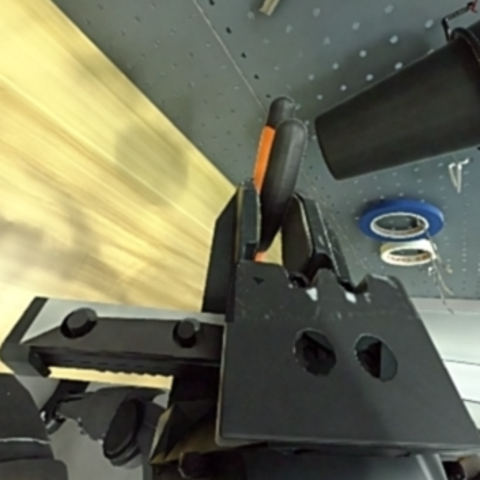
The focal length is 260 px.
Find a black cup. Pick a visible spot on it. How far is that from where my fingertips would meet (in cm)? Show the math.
Where the fingertips would meet: at (269, 182), depth: about 13.0 cm
Black cup: at (438, 87), depth: about 15.8 cm
Ahead = object depth - fingertip depth = 15.8 - 13.0 = 2.8 cm
Right of the fingertips: about 10.6 cm
Down from the fingertips: about -6.2 cm
Straight-line distance = sqrt(ahead^2 + right^2 + down^2) = sqrt(2.8^2 + 10.6^2 + (-6.2)^2) = 12.6 cm
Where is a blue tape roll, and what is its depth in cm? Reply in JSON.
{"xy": [429, 218], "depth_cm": 38.3}
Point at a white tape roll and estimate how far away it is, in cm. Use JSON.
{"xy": [414, 259], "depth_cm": 51.0}
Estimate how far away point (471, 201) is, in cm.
36.4
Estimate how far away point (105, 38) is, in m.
0.27
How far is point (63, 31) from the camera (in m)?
0.25
